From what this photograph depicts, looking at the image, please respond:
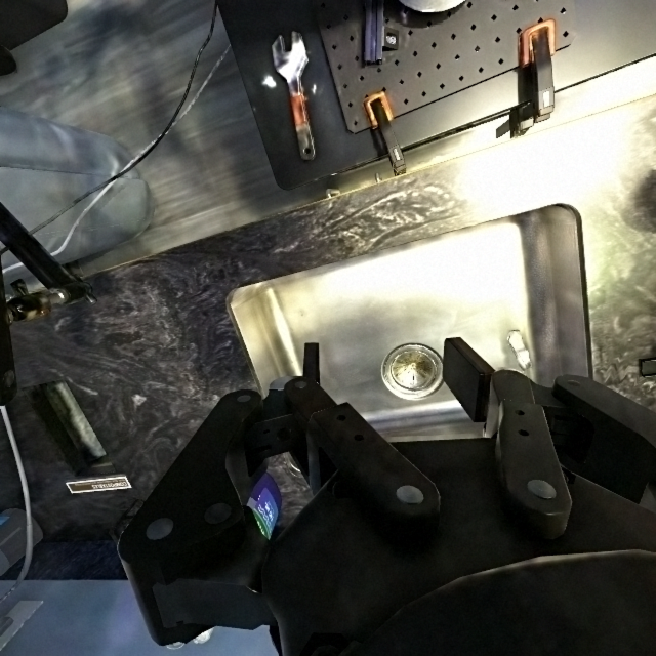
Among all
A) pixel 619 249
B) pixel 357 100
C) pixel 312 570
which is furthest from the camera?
pixel 357 100

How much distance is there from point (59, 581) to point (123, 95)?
1573mm

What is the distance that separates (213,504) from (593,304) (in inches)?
22.01

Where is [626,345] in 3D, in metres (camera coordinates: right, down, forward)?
(0.413, 0.025, 0.484)

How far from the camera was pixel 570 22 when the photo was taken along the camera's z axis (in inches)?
17.34

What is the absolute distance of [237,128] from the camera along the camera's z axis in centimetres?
129.6

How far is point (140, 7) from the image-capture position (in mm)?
1222

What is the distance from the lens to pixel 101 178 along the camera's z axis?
120.0 centimetres

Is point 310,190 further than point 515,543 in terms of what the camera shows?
Yes

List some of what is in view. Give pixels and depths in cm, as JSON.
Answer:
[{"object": "cable", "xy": [29, 539], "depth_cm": 76.6}, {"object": "wrench", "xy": [292, 72], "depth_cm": 51.9}, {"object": "sink strainer", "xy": [415, 369], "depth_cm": 74.8}]

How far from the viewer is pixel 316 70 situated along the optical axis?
0.523 meters

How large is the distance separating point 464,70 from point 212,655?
3.174 ft

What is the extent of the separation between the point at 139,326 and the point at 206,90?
3.527 feet

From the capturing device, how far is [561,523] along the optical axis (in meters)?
0.066

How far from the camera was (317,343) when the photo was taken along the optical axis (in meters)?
0.157

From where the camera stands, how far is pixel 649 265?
44.6 centimetres

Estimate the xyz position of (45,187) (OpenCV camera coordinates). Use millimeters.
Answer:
(-799, -399, 991)

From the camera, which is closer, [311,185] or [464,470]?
[464,470]
